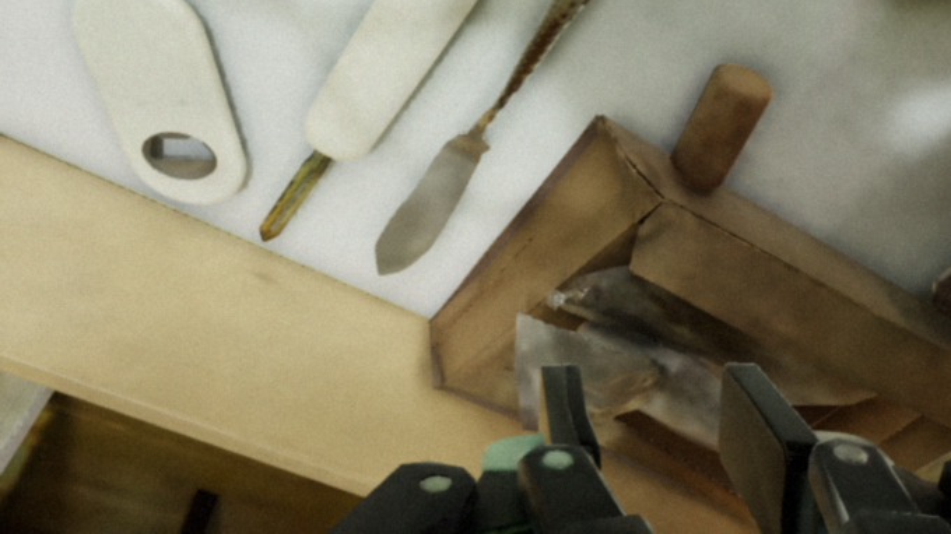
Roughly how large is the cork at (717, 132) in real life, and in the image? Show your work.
True size ≈ 4.9 cm
Endpoints: (691, 185), (750, 68)
Size in pixels = sqrt((750 - 691)^2 + (185 - 68)^2) = 131 px
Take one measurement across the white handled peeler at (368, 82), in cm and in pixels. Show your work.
True size ≈ 2.9 cm
Endpoints: (337, 61), (402, 105)
Size in pixels = sqrt((402 - 337)^2 + (105 - 61)^2) = 78 px
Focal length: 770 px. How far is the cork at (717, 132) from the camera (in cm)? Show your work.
Depth = focal length * true size / size in pixels = 770 * 4.9 / 131 = 28.8 cm
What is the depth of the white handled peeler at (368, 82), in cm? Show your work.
Depth = focal length * true size / size in pixels = 770 * 2.9 / 78 = 28.6 cm
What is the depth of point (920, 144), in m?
0.313
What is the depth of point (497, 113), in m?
0.303
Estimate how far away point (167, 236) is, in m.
0.342
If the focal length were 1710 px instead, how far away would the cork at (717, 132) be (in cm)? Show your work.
Depth = focal length * true size / size in pixels = 1710 * 4.9 / 131 = 64.0 cm
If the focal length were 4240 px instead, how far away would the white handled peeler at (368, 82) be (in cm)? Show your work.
Depth = focal length * true size / size in pixels = 4240 * 2.9 / 78 = 157.6 cm
